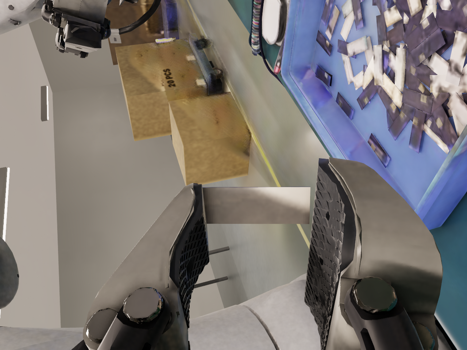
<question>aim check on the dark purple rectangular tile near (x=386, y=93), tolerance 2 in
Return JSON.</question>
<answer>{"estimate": false}</answer>
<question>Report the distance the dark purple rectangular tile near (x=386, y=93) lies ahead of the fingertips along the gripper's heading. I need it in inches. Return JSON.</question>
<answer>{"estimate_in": 8.5}</answer>
